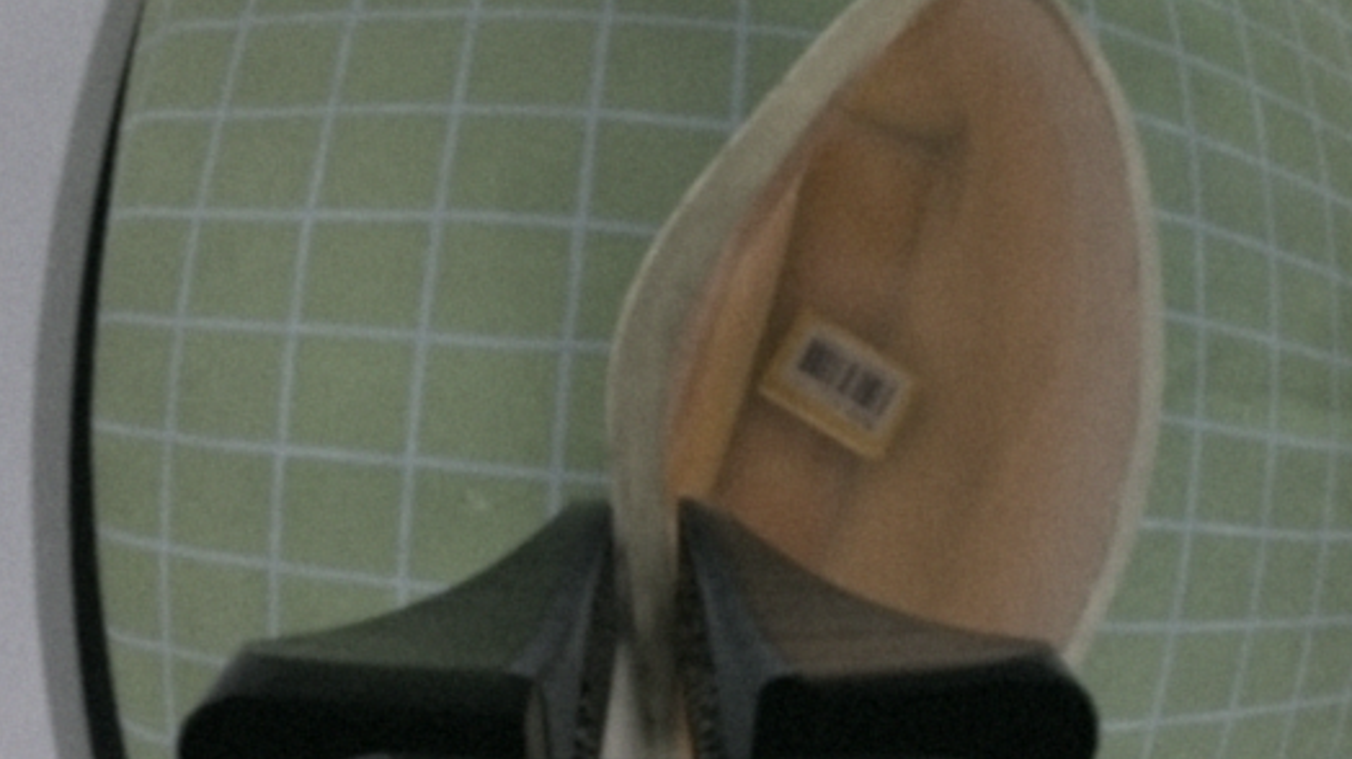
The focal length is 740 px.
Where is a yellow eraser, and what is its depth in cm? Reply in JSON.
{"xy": [834, 388], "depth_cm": 16.6}
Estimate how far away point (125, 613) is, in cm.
23.0
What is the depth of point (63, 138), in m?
0.230
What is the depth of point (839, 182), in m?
0.188
